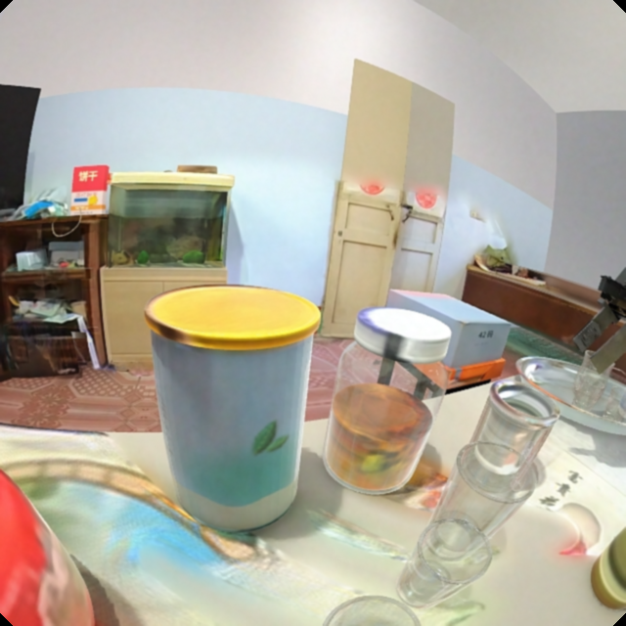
(1) how far past the tall tea can seen at (222, 474) is the silver-rimmed container seen at (519, 406), depth-wise
Tell me briefly.
Solution: by 94 mm
(2) Estimate the distance from the camera to the small glass seen at (427, 567). Answer in a sentence.
Solution: It's 107 mm away.
(3) Distance of pixel (290, 408) from the lens? Tell me briefly.
Solution: Depth: 159 mm.
(4) I want to know how far the jar seen at (356, 446) is from the camera. Tell me briefly.
Solution: Roughly 211 mm.
(5) How much distance separates the camera from pixel (223, 354)? Tell me briefly.
Solution: Roughly 129 mm.
(6) Can you tell how far pixel (249, 514) is from the camera? Answer in a sentence.
Solution: I'd say 166 mm.
